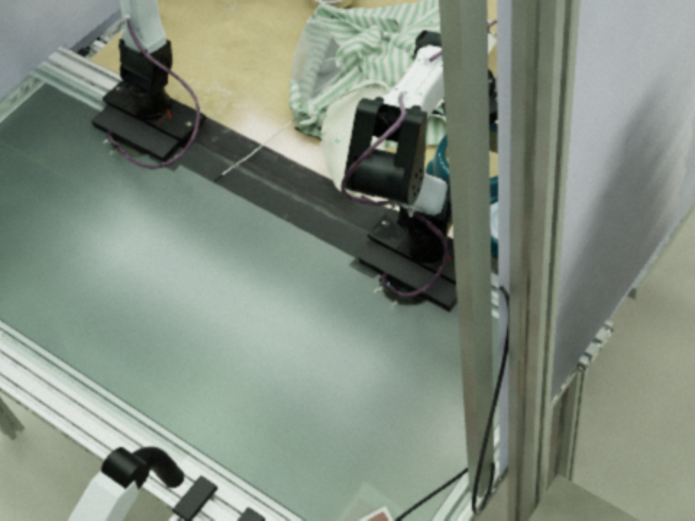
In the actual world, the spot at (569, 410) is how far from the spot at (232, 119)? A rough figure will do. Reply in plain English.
The vector from the spot at (569, 410) to the spot at (232, 119) has a length of 0.8 metres.

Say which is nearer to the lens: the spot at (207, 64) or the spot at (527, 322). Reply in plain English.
Comparing the spot at (207, 64) and the spot at (527, 322), the smaller distance from the camera belongs to the spot at (527, 322).

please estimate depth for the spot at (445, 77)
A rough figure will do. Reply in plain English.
The picture puts the spot at (445, 77) at a depth of 0.9 metres.

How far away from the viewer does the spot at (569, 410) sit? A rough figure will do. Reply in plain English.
The z-distance from the camera to the spot at (569, 410) is 1.8 metres.

